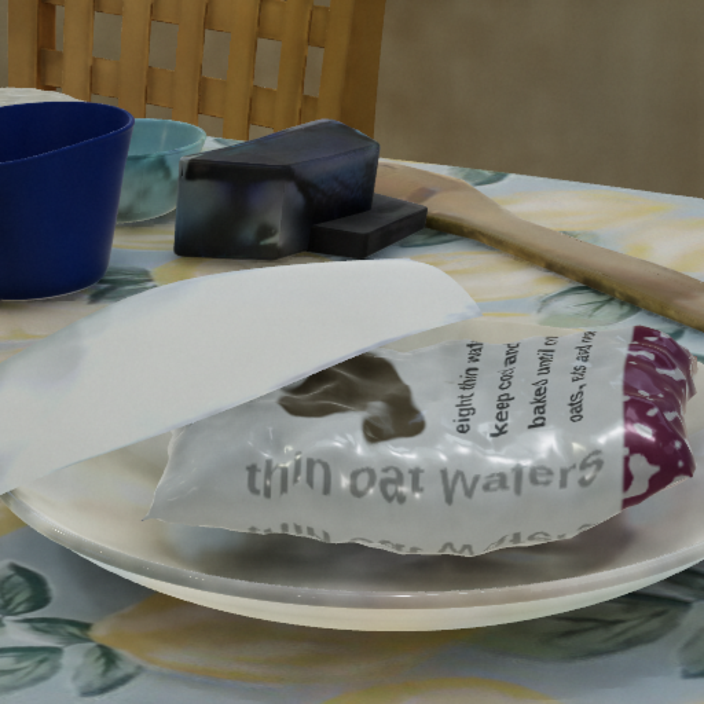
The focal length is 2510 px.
relative depth the black block at pixel (255, 212) wrt the white paper at pixel (234, 330): 0.270 metres
relative depth the surface at (304, 98) wrt the wooden spatula at pixel (600, 272): 0.886 metres
relative depth the surface at (230, 131) wrt the surface at (304, 212): 0.906 metres
relative depth the surface at (231, 3) wrt the surface at (146, 543): 1.188 metres
relative depth the surface at (576, 228) wrt the surface at (106, 607): 0.360 metres
line length the black block at pixel (255, 212) to the wooden spatula at pixel (600, 272): 0.133 metres
